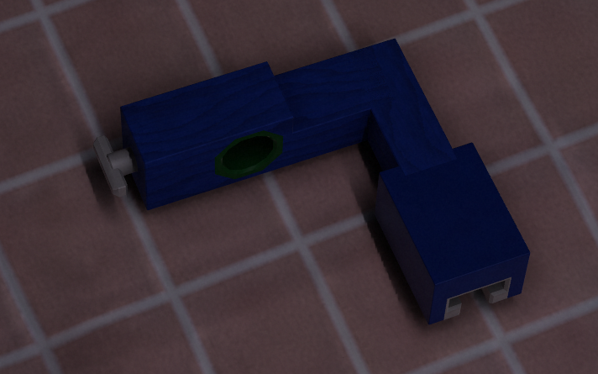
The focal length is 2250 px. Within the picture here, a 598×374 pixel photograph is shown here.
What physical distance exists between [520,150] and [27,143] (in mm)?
140

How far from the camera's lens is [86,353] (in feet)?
1.987

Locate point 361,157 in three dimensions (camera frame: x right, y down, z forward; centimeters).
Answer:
(1.8, -0.8, 63.8)

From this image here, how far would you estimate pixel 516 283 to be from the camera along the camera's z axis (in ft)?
2.004

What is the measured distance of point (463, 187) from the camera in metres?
0.609

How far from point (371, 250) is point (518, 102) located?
0.065 metres

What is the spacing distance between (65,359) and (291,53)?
113 mm

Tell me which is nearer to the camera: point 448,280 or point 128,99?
point 448,280

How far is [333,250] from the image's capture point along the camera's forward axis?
24.60 inches

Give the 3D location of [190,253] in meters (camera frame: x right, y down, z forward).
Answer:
(-0.030, 0.018, 0.621)

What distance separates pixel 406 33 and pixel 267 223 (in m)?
0.074

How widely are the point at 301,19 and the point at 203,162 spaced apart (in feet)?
0.215

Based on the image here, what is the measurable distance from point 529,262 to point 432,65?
66mm

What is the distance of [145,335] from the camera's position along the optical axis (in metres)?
0.609

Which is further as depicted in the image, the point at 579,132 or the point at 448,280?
the point at 579,132

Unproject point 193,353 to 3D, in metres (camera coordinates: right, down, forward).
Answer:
(-0.029, 0.045, 0.609)

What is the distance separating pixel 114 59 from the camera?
0.644m

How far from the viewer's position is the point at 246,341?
61.1 cm

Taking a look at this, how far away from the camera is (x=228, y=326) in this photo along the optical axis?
2.010ft

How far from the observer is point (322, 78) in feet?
2.059
